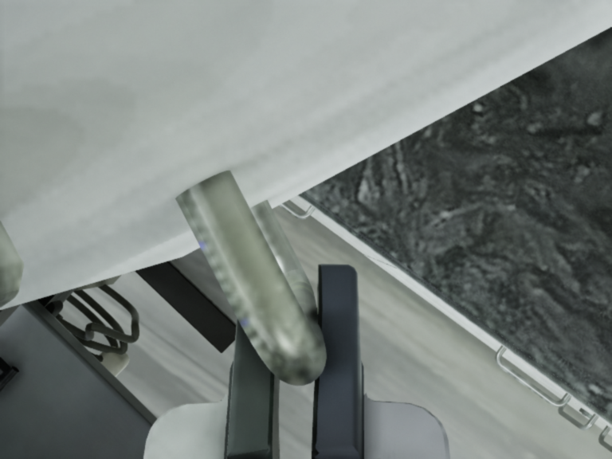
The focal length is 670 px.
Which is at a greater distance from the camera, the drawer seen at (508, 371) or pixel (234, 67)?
The drawer seen at (508, 371)
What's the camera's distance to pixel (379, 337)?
1.593 m
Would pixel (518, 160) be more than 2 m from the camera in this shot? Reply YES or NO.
NO
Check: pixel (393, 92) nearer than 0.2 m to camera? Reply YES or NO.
YES
